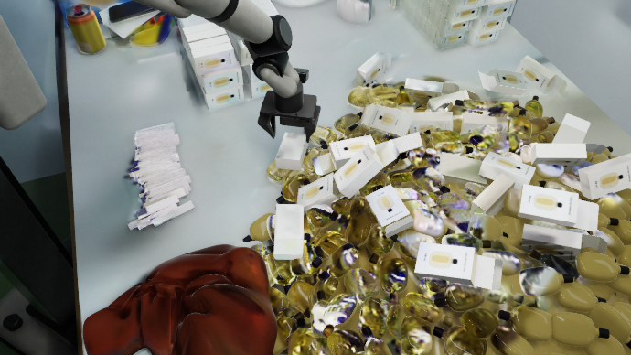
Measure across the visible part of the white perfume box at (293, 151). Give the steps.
Actual size ≈ 5.7 cm
Edge pixels: (279, 147), (304, 155)
Size in the image = sqrt((304 - 279)^2 + (155 - 147)^2) = 26 px
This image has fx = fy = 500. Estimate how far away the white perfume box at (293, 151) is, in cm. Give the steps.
Depth = focal length * actual size / size in the image = 500 * 5.7 / 26 = 109.6 cm
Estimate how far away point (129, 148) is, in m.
1.11
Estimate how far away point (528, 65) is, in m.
1.29
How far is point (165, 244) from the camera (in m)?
0.95
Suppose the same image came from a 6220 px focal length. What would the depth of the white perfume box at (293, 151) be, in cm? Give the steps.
Depth = focal length * actual size / size in the image = 6220 * 5.7 / 26 = 1363.6 cm
